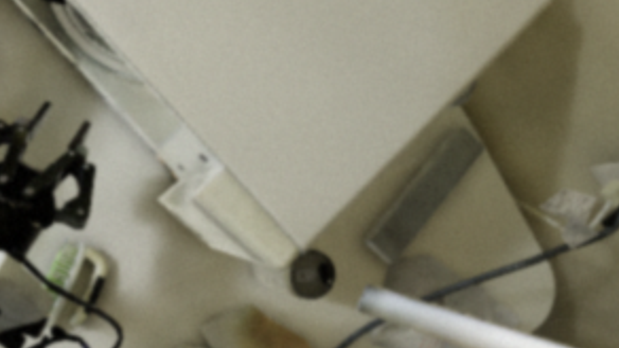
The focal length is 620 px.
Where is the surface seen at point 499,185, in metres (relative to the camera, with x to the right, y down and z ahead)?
(0.272, 0.015, 0.965)

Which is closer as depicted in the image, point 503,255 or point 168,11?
point 168,11

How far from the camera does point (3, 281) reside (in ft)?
1.383

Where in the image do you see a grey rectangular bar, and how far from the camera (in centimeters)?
(461, 160), 91.3 centimeters

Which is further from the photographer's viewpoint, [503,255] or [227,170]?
[503,255]

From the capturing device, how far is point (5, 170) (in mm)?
521

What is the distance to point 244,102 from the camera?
520mm

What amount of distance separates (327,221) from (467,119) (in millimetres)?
480

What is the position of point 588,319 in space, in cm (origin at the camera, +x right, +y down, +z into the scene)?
(43.7, 23.0, 108.1)

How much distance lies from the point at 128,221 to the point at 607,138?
1.946ft

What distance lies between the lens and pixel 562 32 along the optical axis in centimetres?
75.0

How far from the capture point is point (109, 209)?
767 millimetres

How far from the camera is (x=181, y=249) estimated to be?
79.7cm

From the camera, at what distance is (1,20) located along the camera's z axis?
0.731 m

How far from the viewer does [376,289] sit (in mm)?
742

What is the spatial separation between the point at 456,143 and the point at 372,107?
0.385m

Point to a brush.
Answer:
(75, 251)

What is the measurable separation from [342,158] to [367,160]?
24mm
